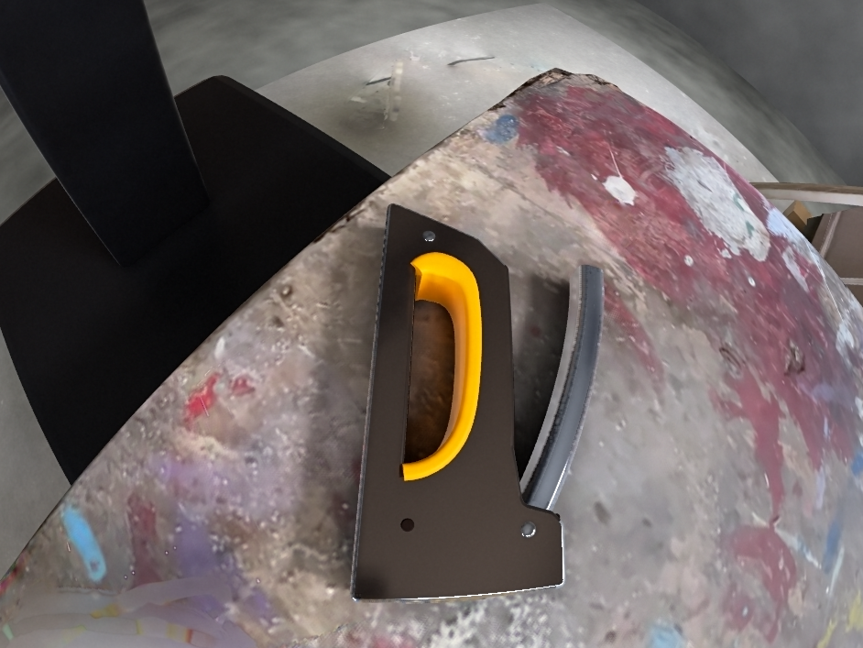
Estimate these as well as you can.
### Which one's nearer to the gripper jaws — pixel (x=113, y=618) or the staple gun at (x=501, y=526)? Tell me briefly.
closer: the staple gun at (x=501, y=526)

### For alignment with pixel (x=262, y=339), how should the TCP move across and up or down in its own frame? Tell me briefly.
The gripper should go 0.059 m left and 0.052 m up.

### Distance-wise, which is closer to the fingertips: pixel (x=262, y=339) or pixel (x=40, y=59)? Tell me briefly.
Nearer: pixel (x=262, y=339)

